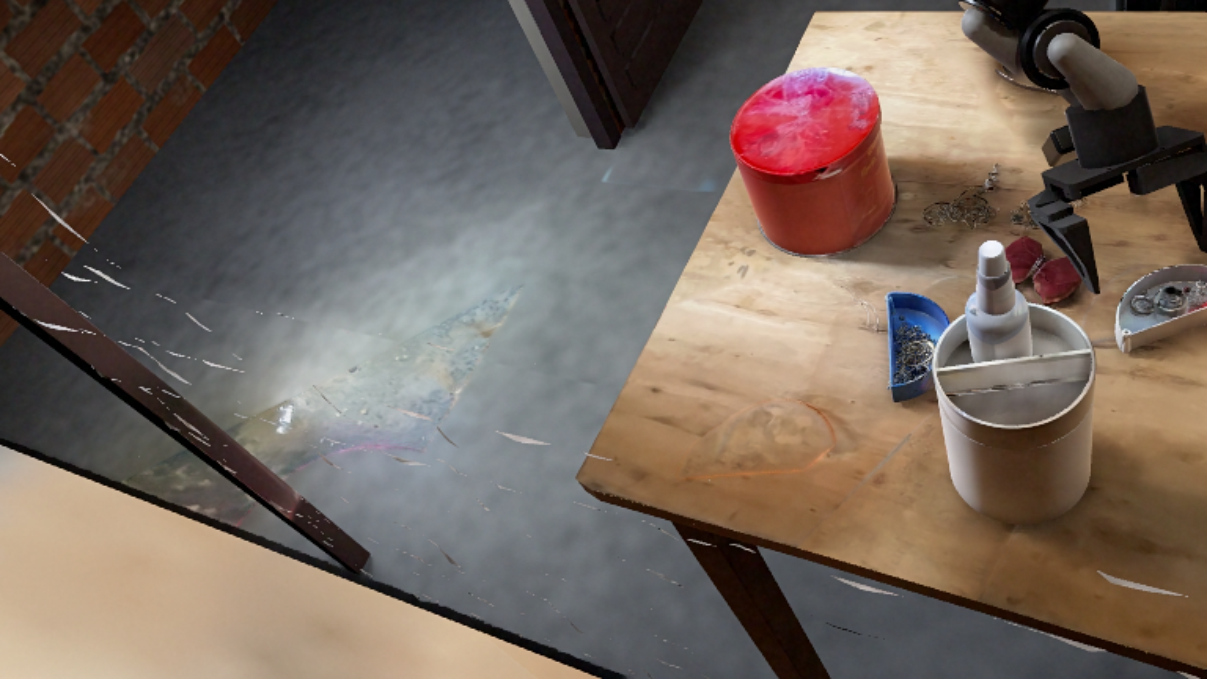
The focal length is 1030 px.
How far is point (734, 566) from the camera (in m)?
1.05
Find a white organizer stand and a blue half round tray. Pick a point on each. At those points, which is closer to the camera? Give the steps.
White organizer stand: at (1025, 462), depth ≈ 69.5 cm
Blue half round tray: at (917, 313), depth ≈ 90.8 cm
Comparison: 69.5 < 90.8
Answer: white organizer stand
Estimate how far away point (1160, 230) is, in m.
0.87
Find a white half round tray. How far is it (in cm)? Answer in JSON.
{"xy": [1148, 327], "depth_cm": 82.5}
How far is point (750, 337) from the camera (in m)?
0.96
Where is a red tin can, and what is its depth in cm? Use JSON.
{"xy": [849, 205], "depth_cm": 93.3}
